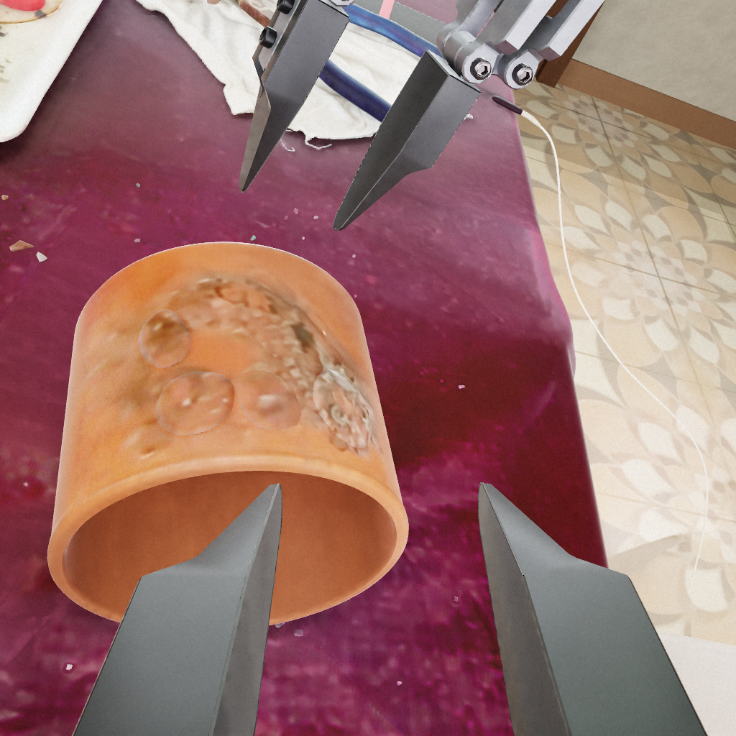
The 3D distance between the orange clay pot at pixel column 290, row 311 and the blue handled nippers at pixel column 361, row 99 comes to 34.2 cm.
From where the picture was taken, the blue handled nippers at pixel column 361, row 99 are about 56.9 cm away.
The orange clay pot at pixel column 290, row 311 is at a depth of 27.3 cm.
The camera's distance to the charging cable at pixel column 518, row 109 comes out to 68.6 cm.
Checking the spot at pixel column 525, row 495 against the spot at pixel column 604, row 681, the farther from the camera turns out to be the spot at pixel column 525, row 495.
